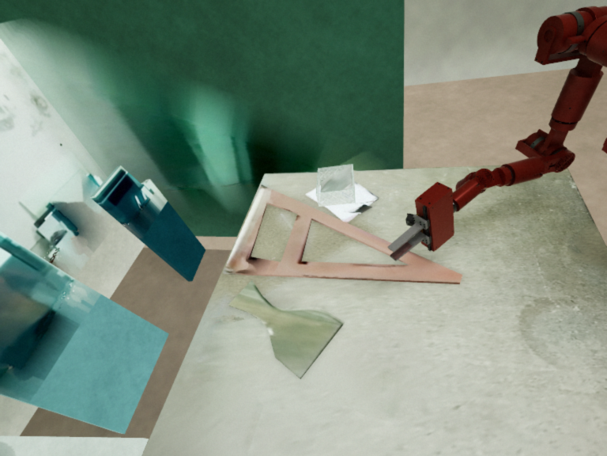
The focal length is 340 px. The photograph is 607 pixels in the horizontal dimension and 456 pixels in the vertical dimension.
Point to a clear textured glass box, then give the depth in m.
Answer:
(338, 200), 1.200 m

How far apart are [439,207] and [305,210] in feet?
1.79

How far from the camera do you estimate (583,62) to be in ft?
2.61

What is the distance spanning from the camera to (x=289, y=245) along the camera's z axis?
3.677 ft

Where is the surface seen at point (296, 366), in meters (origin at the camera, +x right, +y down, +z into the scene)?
(-0.017, 0.342, 0.842)

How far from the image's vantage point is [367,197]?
1209 mm

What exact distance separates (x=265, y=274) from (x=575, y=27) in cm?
94.8

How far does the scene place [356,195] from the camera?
1.23 meters

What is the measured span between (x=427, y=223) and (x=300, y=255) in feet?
1.41

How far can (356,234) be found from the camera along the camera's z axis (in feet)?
3.59

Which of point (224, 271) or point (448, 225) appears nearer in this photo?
point (448, 225)

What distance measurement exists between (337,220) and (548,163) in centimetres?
60.8

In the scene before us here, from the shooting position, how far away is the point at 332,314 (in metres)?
0.92

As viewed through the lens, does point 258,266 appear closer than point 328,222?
Yes

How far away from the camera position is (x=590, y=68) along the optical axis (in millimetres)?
783

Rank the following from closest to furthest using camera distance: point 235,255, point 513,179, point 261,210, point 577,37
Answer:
point 577,37 → point 513,179 → point 235,255 → point 261,210

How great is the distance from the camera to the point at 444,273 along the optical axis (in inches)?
36.70

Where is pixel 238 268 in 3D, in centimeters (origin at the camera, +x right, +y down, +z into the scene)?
(-21.1, 13.2, 109.8)
